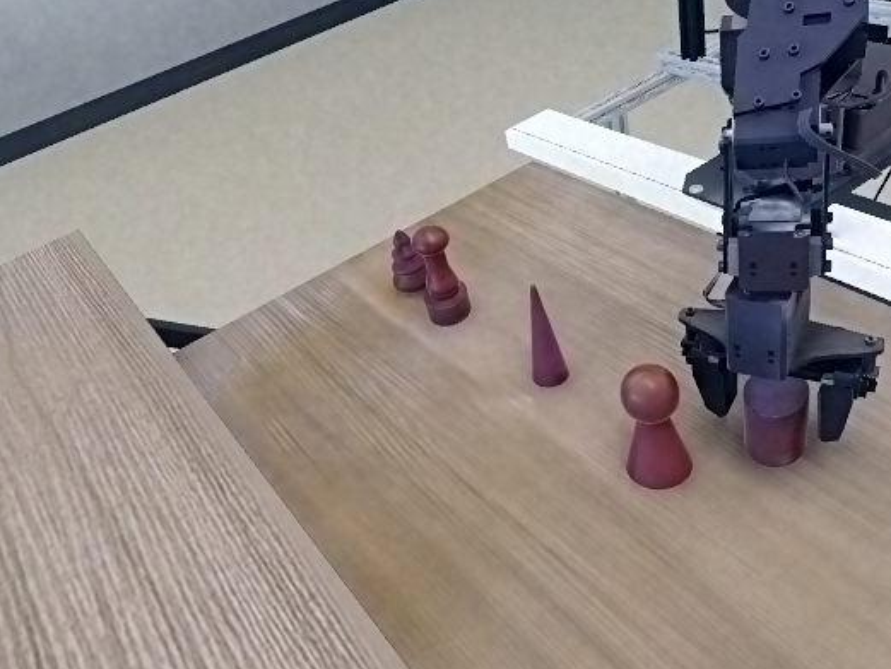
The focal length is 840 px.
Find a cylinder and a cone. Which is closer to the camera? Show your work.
Cylinder: pixel (782, 423), depth ≈ 45.2 cm
Cone: pixel (542, 336), depth ≈ 54.3 cm
Depths: 45.2 < 54.3
Answer: cylinder
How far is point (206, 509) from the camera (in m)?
0.357
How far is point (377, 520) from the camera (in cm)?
50.3
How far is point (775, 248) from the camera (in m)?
0.367
